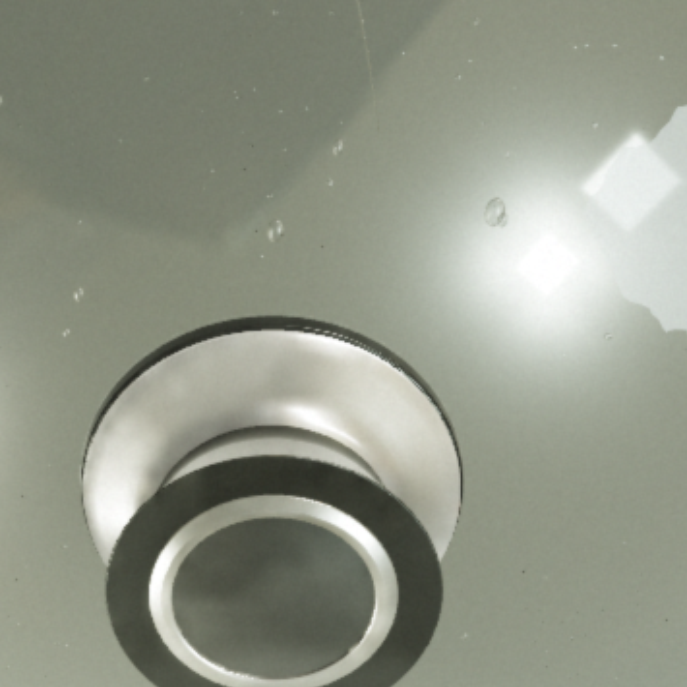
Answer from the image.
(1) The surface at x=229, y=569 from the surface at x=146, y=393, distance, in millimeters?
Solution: 30mm
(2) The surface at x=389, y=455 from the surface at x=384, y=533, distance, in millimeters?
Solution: 19mm
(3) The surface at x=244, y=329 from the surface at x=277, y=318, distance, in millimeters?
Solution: 5mm
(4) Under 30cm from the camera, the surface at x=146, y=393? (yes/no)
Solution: yes
